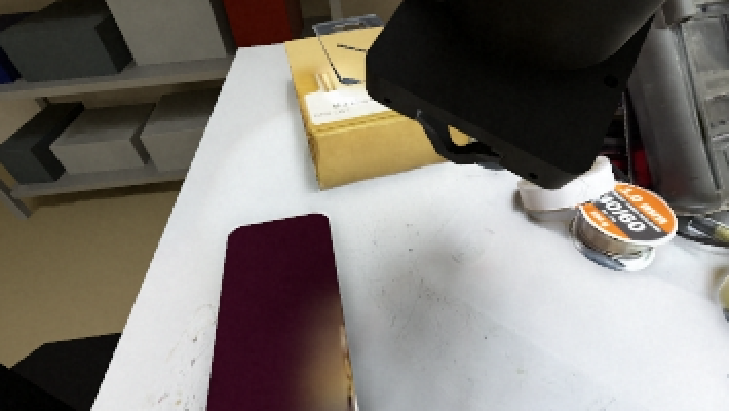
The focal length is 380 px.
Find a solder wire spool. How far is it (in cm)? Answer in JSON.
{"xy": [608, 229], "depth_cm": 23.2}
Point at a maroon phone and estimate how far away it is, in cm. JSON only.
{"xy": [286, 299], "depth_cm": 22.7}
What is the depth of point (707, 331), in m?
0.211
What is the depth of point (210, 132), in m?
0.393
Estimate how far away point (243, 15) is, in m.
1.100
